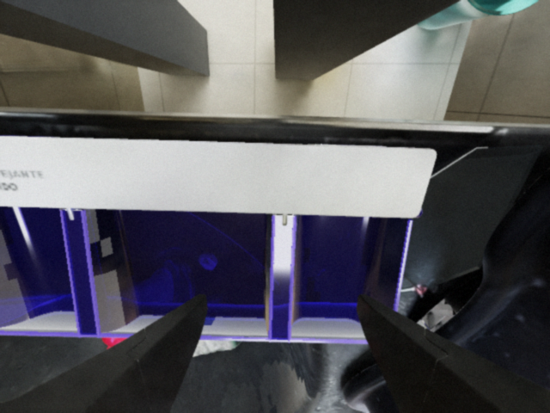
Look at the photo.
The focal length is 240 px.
Point 54,3 sits 39.0 centimetres from the gripper's fingertips.
The z-distance from the camera to point 379,20 is 23.1 centimetres.
Along where the gripper points, the separation between its tips and point 200,131 is 4.4 centimetres.
The gripper is lined up with point 379,20 once it moves 9.5 centimetres to the right and 17.3 centimetres up.
Going by the hand-eye camera, the hand must shift toward point 200,131 up.
To line the gripper up with point 200,131, it needs to move 4.6 centimetres to the left.
